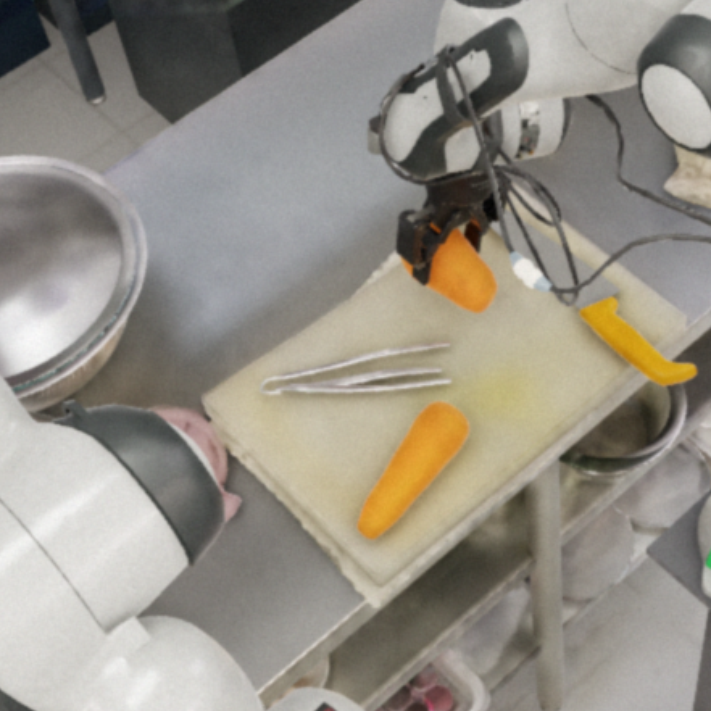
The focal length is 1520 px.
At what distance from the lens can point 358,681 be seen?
1.89 m

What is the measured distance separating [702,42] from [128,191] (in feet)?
3.53

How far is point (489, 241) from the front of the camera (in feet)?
5.84

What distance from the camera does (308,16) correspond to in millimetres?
2719

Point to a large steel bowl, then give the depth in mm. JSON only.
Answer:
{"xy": [55, 382], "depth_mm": 1638}

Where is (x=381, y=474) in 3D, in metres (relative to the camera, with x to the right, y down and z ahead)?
(0.027, 0.126, 1.619)

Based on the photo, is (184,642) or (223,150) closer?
(184,642)

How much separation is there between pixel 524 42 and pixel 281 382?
1.990 ft

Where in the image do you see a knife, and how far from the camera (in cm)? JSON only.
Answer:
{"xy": [605, 324], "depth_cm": 166.8}

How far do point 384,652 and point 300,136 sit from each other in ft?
2.17

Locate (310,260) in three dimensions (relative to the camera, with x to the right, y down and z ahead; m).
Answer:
(-0.055, -0.115, 1.842)

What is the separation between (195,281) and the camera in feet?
6.05

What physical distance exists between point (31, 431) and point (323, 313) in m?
0.91

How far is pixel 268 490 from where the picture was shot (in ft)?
5.47

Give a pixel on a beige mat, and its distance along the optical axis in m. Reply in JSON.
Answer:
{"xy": [336, 552], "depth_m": 1.611}

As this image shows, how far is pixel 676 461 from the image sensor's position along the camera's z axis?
2.27m

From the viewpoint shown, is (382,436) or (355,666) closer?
(382,436)

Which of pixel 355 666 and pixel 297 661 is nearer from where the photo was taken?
pixel 297 661

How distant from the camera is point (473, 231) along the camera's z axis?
1680 mm

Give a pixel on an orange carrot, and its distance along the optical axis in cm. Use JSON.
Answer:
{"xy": [445, 432], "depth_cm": 157.8}

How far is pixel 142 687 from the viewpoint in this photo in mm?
859
